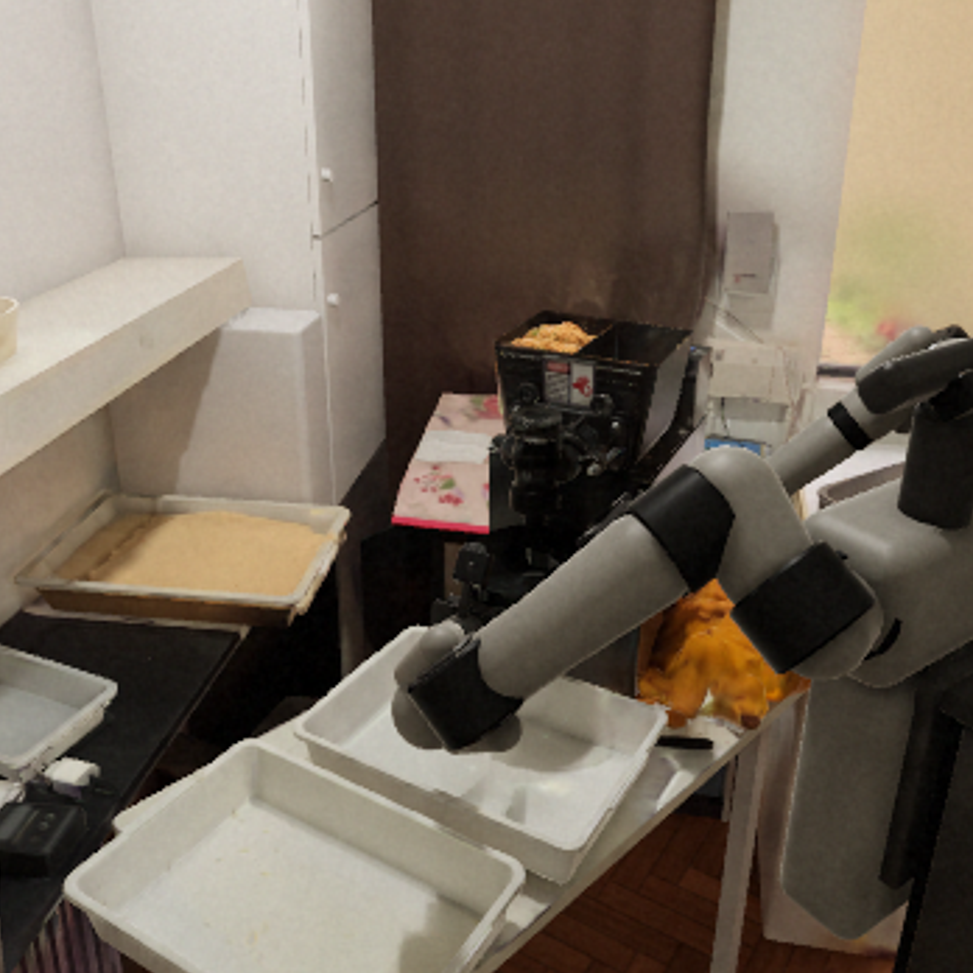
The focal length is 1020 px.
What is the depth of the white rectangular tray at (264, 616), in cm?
189.9
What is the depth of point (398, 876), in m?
1.280
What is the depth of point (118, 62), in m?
1.940
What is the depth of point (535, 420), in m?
1.398
